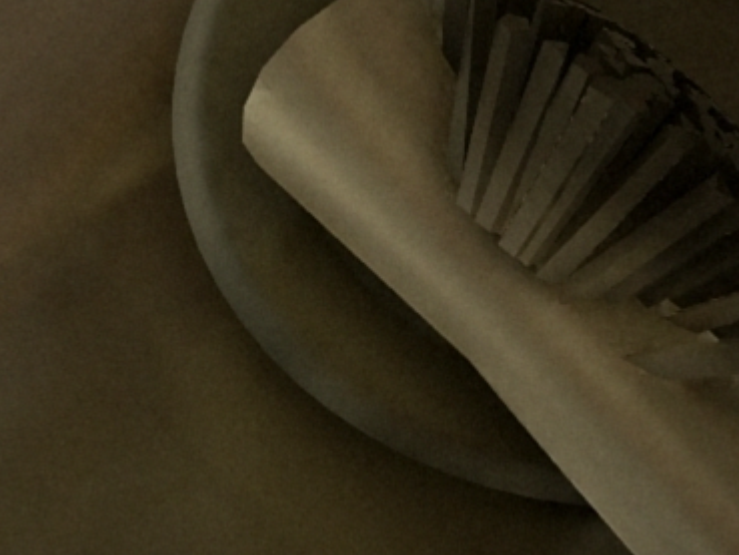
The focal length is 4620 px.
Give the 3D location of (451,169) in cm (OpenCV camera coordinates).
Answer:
(0.9, -1.2, 53.0)

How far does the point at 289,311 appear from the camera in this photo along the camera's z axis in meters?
0.555

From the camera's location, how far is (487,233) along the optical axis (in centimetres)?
52.7

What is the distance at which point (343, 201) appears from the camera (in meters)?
0.537

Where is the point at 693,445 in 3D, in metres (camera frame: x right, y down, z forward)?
(0.036, 0.018, 0.509)

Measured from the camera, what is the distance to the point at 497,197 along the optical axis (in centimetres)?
51.8

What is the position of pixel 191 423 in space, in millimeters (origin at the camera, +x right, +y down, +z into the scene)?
(-21, 17, 551)

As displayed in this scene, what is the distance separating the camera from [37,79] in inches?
22.69

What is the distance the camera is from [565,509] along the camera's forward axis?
21.43 inches

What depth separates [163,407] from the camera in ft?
1.812

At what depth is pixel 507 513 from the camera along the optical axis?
1.785 feet

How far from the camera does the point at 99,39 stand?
58.0 centimetres
